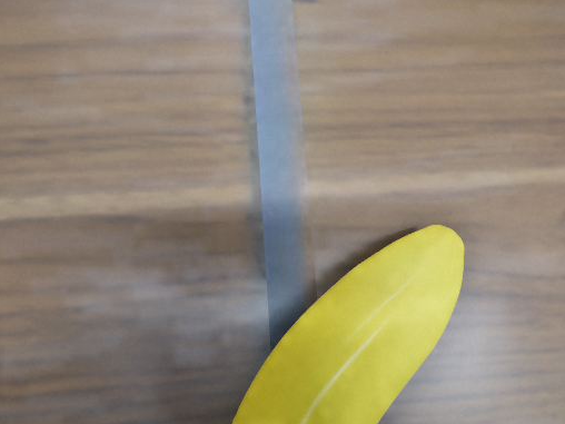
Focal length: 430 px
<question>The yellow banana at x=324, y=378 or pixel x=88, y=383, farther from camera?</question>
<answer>pixel x=88, y=383</answer>
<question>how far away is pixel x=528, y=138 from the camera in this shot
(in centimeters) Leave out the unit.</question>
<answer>17.2</answer>
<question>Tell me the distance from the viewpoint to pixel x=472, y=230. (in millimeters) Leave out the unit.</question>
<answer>163</answer>
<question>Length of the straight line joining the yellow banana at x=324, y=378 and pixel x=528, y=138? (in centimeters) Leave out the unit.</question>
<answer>12.7</answer>
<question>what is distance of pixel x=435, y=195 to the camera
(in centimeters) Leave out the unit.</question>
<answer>16.6</answer>
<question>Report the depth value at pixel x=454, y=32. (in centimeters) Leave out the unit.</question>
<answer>18.0</answer>
